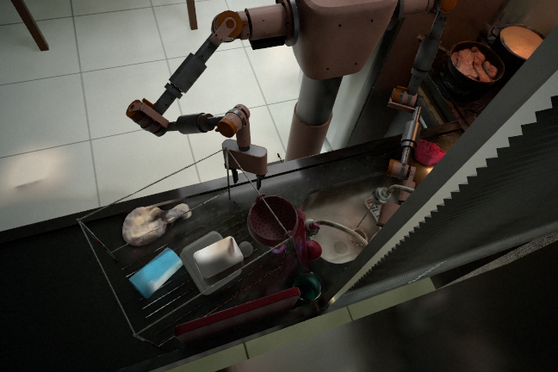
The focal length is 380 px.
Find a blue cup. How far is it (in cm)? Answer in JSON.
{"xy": [164, 259], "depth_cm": 116.6}
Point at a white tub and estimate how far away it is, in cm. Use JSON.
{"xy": [225, 256], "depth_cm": 112.6}
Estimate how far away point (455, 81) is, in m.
1.743
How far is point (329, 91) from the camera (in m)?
1.498
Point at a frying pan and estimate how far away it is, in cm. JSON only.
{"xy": [459, 77], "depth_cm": 165.0}
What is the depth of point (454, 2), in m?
1.314
